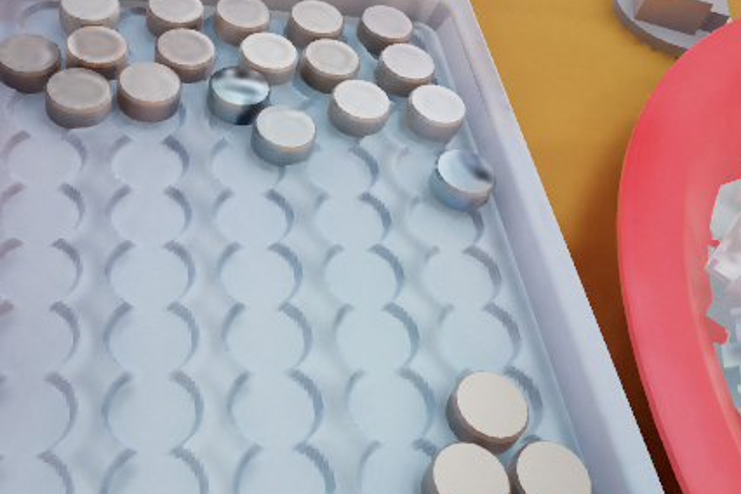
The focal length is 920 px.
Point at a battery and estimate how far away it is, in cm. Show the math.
Pixel: (458, 183)
Opposite edges: (433, 166), (490, 194)
Span in pixels = √((490 - 433)² + (194 - 166)²) = 64 px
Real span ≈ 1.1 cm
Depth = focal length · real span / span in pixels = 920 · 1.1 / 64 = 15.8 cm
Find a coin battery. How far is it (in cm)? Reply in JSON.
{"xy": [480, 493], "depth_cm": 11.8}
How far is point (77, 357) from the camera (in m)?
0.125
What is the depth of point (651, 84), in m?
0.223
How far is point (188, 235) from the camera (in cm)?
14.3
